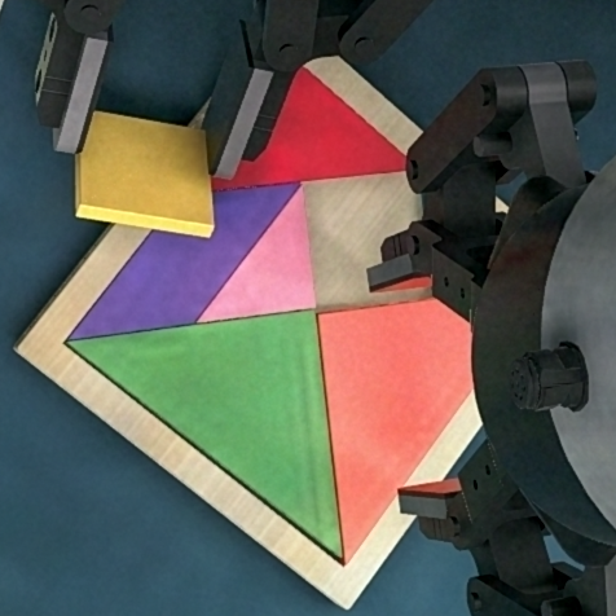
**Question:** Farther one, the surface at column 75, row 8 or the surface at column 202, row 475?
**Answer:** Of the surface at column 75, row 8 and the surface at column 202, row 475, the more remote from the camera is the surface at column 202, row 475.

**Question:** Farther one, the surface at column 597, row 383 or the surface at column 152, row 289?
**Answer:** Of the surface at column 597, row 383 and the surface at column 152, row 289, the more remote from the camera is the surface at column 152, row 289.

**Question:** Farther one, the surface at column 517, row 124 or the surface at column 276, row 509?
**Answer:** Of the surface at column 517, row 124 and the surface at column 276, row 509, the more remote from the camera is the surface at column 276, row 509.

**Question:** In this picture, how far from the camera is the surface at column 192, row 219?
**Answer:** From the viewpoint of this photo, the surface at column 192, row 219 is 434 millimeters away.

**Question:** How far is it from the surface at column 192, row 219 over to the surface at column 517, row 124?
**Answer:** The segment joining the surface at column 192, row 219 and the surface at column 517, row 124 has a length of 96 millimeters.

